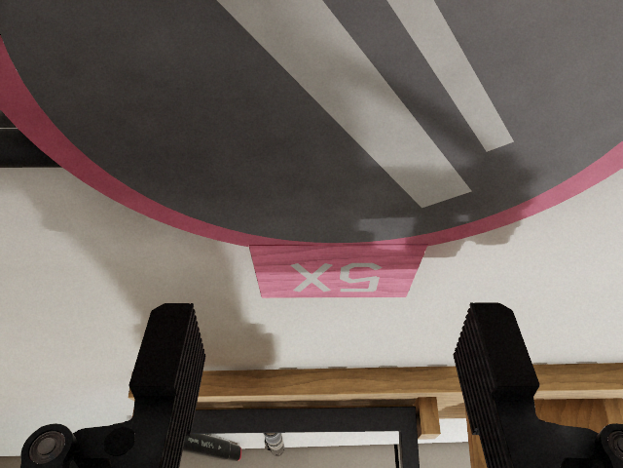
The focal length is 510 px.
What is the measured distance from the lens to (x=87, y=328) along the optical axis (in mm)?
173

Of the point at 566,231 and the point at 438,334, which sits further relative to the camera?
the point at 438,334

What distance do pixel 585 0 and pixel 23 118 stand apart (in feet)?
0.231

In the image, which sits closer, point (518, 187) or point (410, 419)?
point (518, 187)

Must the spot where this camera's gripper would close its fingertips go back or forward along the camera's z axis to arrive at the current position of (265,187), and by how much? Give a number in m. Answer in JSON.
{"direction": "back", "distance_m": 0.019}

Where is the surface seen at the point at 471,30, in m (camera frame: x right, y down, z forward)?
(0.018, -0.023, 0.057)

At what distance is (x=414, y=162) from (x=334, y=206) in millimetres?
17

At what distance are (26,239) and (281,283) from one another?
6.0 centimetres

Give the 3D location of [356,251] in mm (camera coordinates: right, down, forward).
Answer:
(9, 3, 104)

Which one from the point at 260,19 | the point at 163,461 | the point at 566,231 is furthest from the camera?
the point at 566,231

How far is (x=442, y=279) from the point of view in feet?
0.453

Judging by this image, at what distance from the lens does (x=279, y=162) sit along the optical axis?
0.255 ft

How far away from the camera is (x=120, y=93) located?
0.213 ft

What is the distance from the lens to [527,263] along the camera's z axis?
0.426 ft

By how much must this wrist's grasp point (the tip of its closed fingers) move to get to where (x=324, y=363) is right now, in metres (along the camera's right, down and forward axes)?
(0.002, 0.030, 0.110)

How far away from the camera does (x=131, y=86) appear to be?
64 mm

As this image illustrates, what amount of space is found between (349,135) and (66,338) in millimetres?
154

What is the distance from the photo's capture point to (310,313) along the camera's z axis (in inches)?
6.35

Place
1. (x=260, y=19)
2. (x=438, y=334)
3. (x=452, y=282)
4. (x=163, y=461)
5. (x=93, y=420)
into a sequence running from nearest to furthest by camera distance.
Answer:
(x=260, y=19) < (x=163, y=461) < (x=452, y=282) < (x=438, y=334) < (x=93, y=420)

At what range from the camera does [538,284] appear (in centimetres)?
14.1

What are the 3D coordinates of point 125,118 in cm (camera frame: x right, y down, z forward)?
(-2.5, -1.6, 6.9)

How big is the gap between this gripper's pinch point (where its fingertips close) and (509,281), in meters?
0.063

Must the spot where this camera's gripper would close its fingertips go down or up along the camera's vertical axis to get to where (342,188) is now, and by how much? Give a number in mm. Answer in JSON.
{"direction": "up", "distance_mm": 31}

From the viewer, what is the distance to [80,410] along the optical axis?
30.9 centimetres

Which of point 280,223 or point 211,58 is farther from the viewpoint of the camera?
point 280,223

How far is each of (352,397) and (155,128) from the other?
0.573ft

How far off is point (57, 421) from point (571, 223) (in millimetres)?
349
